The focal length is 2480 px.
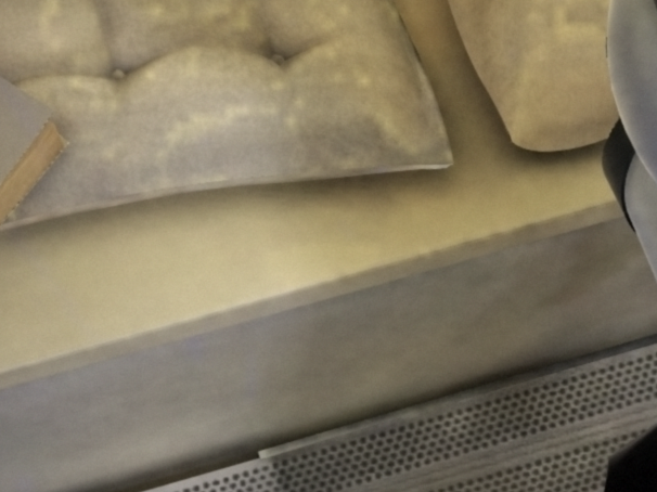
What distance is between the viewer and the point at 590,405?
1.358 m

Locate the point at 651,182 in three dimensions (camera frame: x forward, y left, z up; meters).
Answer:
(1.031, -0.134, 0.026)

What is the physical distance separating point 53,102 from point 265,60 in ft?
0.331

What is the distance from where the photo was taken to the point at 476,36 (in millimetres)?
1180

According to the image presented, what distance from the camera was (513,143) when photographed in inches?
46.32

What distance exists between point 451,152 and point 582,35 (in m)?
0.083

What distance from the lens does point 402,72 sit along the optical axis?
3.839ft

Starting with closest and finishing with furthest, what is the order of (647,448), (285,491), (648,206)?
(648,206)
(647,448)
(285,491)

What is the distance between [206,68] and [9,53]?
92 mm

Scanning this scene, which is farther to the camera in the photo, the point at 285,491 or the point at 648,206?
the point at 285,491

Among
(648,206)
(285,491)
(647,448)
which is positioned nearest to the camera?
(648,206)

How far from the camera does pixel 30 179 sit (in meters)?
1.119

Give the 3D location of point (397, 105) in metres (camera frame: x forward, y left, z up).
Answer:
(1.160, -0.032, 0.066)

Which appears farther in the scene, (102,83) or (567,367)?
(567,367)

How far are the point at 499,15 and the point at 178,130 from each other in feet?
0.530

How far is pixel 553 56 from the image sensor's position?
45.91 inches

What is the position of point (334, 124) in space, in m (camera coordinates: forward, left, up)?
(1.153, -0.003, 0.057)

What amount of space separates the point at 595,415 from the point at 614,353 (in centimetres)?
3.9

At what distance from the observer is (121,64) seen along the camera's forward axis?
1.161 m

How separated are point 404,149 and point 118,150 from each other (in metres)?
0.134

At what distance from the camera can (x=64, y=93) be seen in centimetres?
114.2

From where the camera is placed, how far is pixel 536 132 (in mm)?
1175

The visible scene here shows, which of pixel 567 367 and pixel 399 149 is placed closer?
pixel 399 149
